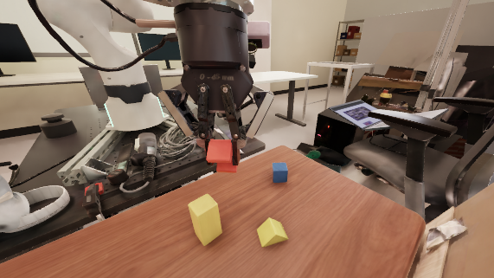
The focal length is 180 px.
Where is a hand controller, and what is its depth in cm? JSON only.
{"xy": [6, 204], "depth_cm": 29.6}
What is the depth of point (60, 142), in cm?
60.0
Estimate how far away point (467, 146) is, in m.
0.871
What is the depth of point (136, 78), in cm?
53.7
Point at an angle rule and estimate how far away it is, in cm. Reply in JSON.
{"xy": [120, 170], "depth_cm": 40.3}
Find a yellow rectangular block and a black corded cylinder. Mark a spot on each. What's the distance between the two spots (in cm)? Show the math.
Yellow rectangular block: pixel (202, 217), depth ~ 22.4 cm
Black corded cylinder: pixel (149, 156), depth ~ 45.1 cm
Difference in the image plane ~ 23.2 cm
Depth difference = 45.1 - 22.4 = 22.7 cm
Straight-line distance = sqrt(difference in the image plane**2 + depth difference**2) = sqrt(23.2**2 + 22.7**2) = 32.5 cm
